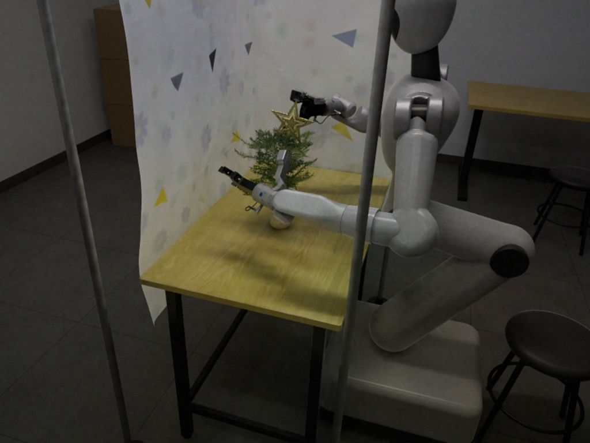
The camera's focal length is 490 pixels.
Could you estimate how far the gold star ornament at column 287, row 119 is from the camera? In m, please.
Answer: 1.52 m
Quick one: depth of the surface at column 402, row 361? In m, please.
Answer: 1.79 m
Could you check if the stool at column 547, row 332 is closer to the camera than 3 m?
Answer: Yes
Could you figure out which of the surface at column 123, row 244 and the surface at column 363, row 314 is farther away?
Answer: The surface at column 123, row 244
Which is nearer to the camera, would you say: the surface at column 407, row 166 or the surface at column 106, row 393?
Answer: The surface at column 407, row 166
Need depth of the surface at column 322, row 400 from the camera. In m, please.
Answer: 1.79 m
Guess how far the surface at column 483, row 380 is from the lens. In m, please.
Answer: 2.10 m
For the log: distance between the gold star ornament at column 287, row 119 and the stool at column 547, row 332? In m, please.
Answer: 1.15 m
